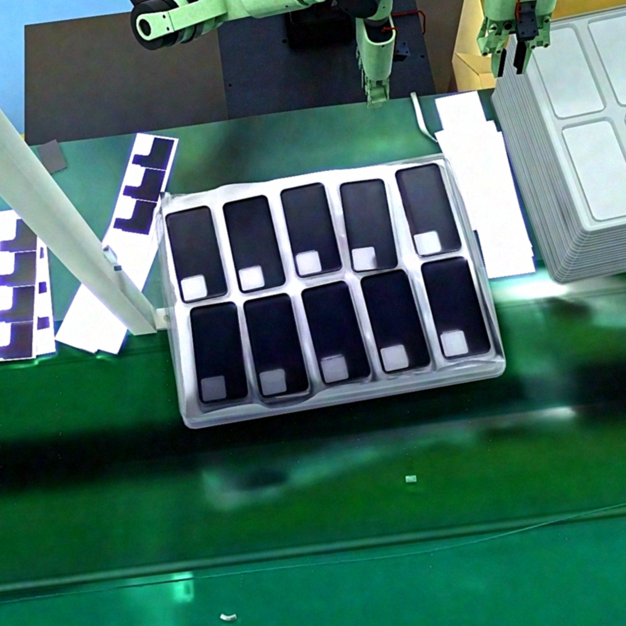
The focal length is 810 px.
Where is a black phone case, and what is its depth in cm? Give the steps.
Location: (196, 252)
Edge pixels: (173, 259), (219, 249)
Span in pixels = sqrt((219 - 173)**2 + (259 - 249)**2) = 47 px
True span ~ 8.1 cm
Distance = focal length * true span / span in pixels = 810 * 8.1 / 47 = 139.6 cm
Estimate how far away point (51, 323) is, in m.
1.421
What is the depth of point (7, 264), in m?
1.460
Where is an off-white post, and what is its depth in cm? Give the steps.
Location: (42, 204)
Edge pixels: (18, 214), (57, 184)
Span in pixels = sqrt((57 - 18)**2 + (214 - 184)**2) = 49 px
True span ~ 5.9 cm
Distance = focal length * true span / span in pixels = 810 * 5.9 / 49 = 97.5 cm
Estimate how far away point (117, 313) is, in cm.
129.2
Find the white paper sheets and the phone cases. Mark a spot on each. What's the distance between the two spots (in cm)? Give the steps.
White paper sheets: pixel (502, 243), depth ~ 142.6 cm
Phone cases: pixel (421, 210), depth ~ 140.8 cm
Gap in the image plane ~ 15.4 cm
Depth gap = 142.6 - 140.8 = 1.8 cm
Distance = sqrt(gap in the image plane**2 + depth gap**2) = sqrt(15.4**2 + 1.8**2) = 15.5 cm
